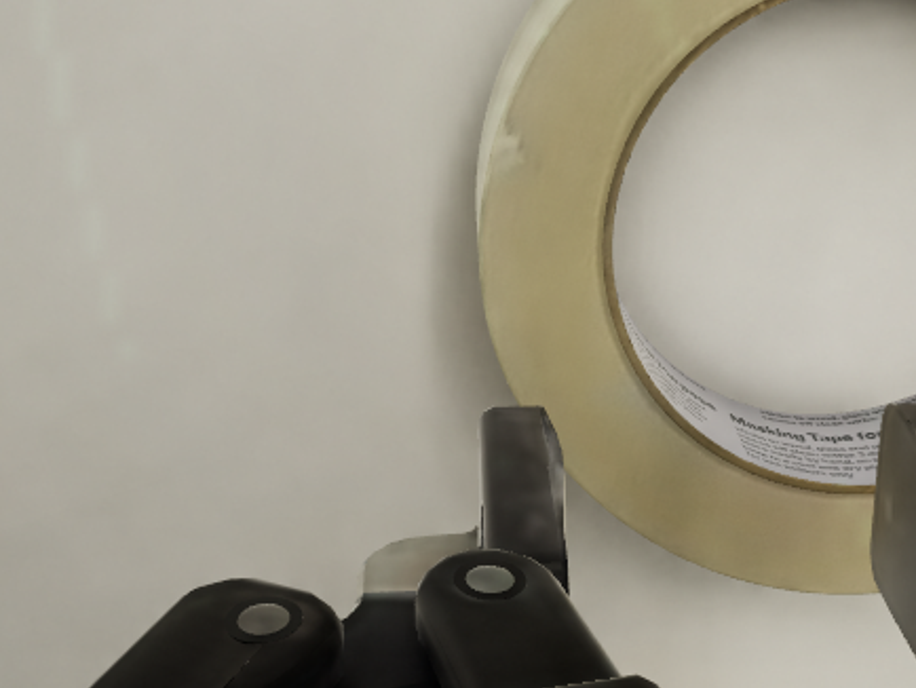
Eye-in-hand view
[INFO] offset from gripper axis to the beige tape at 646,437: Right by 2 mm, then down by 19 mm
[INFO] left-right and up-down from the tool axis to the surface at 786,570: Right by 25 mm, then down by 42 mm
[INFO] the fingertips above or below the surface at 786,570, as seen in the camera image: Above
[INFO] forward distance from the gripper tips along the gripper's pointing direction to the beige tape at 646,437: 53 mm
